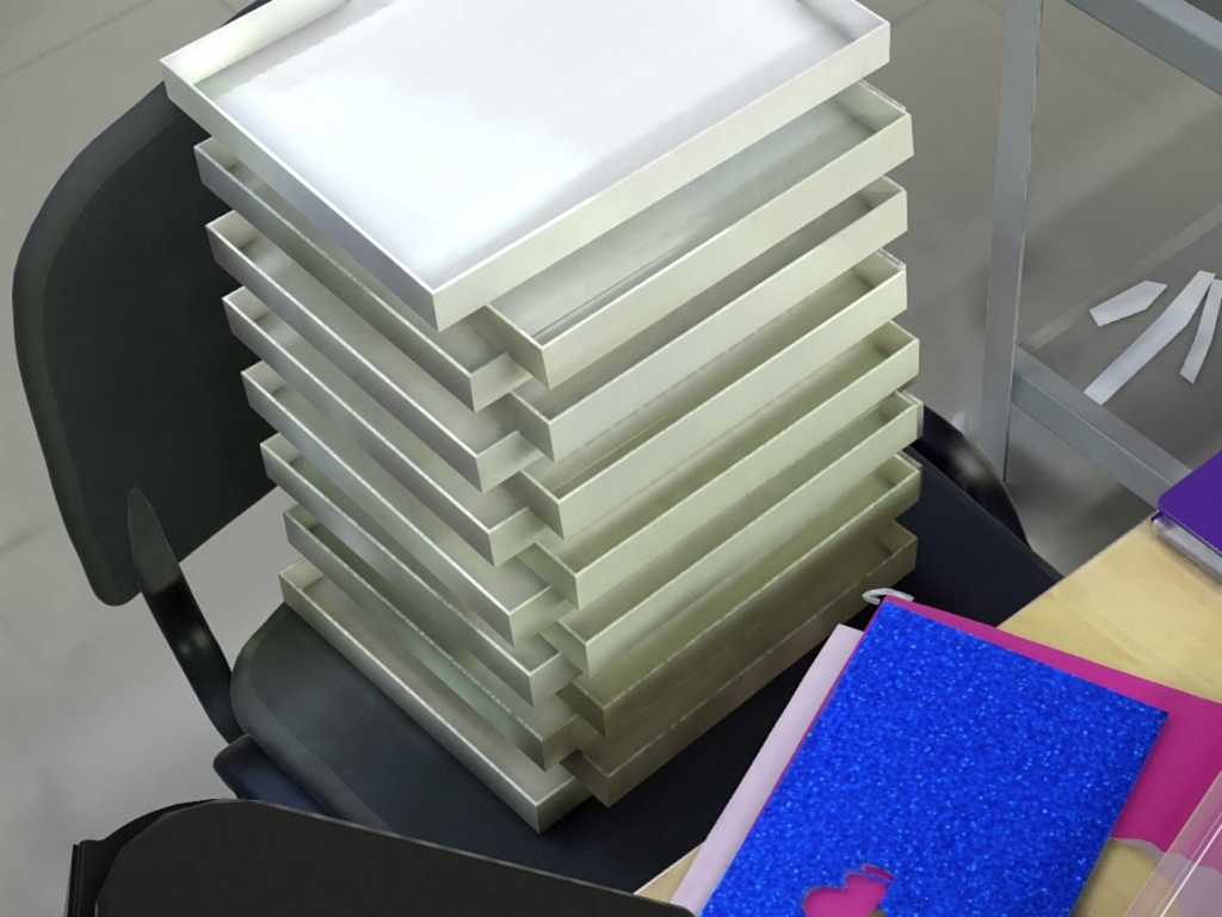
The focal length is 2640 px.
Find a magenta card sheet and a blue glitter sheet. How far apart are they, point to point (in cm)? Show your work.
Magenta card sheet: pixel (1180, 754), depth ≈ 125.8 cm
Blue glitter sheet: pixel (943, 798), depth ≈ 124.7 cm
Gap in the image plane ≈ 11.6 cm
Depth gap = 125.8 − 124.7 = 1.1 cm
Straight-line distance = √(gap in the image plane² + depth gap²) = √(11.6² + 1.1²) = 11.7 cm
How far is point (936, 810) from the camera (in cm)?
124.2
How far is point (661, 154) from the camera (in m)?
1.374
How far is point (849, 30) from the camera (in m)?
1.428
